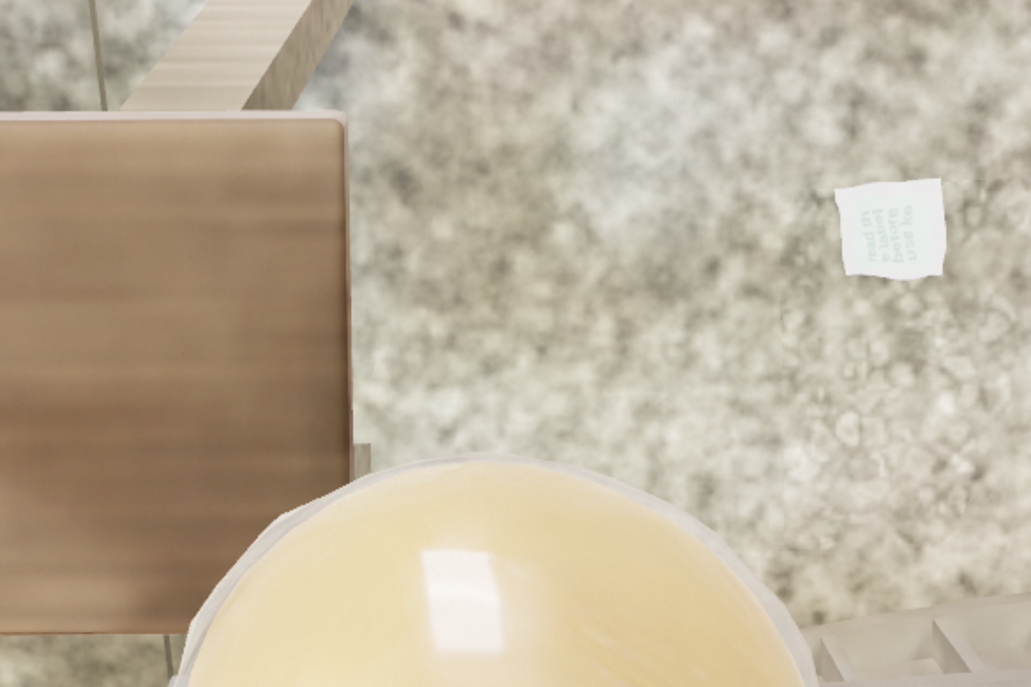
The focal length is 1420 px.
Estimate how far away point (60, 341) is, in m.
0.35
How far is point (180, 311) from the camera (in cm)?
35.0
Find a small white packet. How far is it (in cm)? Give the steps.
Pixel: (915, 218)
Edges: (842, 236), (944, 225)
Apparent size = √((944 − 842)² + (236 − 225)²) = 103 px
Physical size ≈ 4.0 cm
Depth = focal length × physical size ÷ apparent size = 1420 × 4.0 ÷ 103 = 55.1 cm
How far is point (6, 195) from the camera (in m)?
0.34
